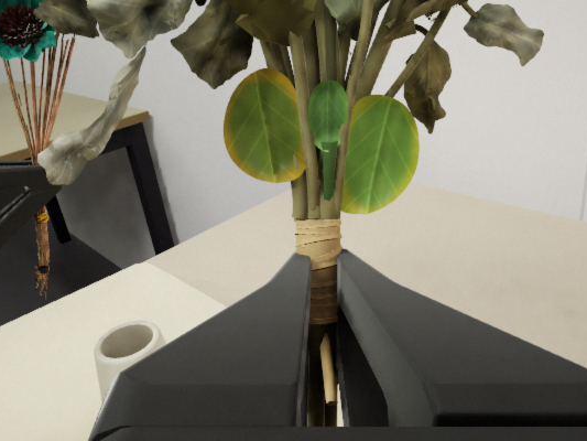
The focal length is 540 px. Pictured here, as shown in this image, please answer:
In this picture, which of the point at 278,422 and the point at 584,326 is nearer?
the point at 278,422

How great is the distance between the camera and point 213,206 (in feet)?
4.88

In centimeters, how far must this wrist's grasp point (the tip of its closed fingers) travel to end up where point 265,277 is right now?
51.4

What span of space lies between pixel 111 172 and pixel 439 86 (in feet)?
6.44

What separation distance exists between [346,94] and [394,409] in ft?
0.22

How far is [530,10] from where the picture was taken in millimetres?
670

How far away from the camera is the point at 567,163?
710mm

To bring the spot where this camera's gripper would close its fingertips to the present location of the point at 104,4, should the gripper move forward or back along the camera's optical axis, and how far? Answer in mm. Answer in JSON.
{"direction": "back", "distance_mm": 33}

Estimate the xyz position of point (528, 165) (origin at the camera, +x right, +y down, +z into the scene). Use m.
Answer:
(0.329, -0.076, 0.753)

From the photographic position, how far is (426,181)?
89.7cm

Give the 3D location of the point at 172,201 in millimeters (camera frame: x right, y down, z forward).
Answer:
(-377, -60, 1670)

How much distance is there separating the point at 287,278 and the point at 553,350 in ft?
1.49

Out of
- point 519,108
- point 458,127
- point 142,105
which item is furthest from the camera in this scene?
point 142,105

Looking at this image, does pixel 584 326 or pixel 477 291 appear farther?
pixel 477 291

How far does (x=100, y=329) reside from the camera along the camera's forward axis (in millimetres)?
584

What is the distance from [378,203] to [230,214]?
1325 mm

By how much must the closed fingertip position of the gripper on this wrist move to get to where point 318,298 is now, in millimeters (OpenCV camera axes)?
(-1, 4, -14)

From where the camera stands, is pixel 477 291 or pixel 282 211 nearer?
pixel 477 291

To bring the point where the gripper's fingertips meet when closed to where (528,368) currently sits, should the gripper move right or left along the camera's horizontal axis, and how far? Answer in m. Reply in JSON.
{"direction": "right", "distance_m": 0.018}

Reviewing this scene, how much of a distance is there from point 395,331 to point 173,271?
0.63 metres

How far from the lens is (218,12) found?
11.1cm

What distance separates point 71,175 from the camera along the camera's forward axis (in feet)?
0.33

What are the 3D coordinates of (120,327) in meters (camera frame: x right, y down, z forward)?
(-0.113, 0.070, 0.349)

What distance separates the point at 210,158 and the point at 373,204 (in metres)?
1.30

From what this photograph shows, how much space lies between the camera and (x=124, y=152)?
1.80 meters

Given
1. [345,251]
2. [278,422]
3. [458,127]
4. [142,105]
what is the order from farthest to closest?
[142,105], [458,127], [345,251], [278,422]

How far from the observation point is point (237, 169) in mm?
1319
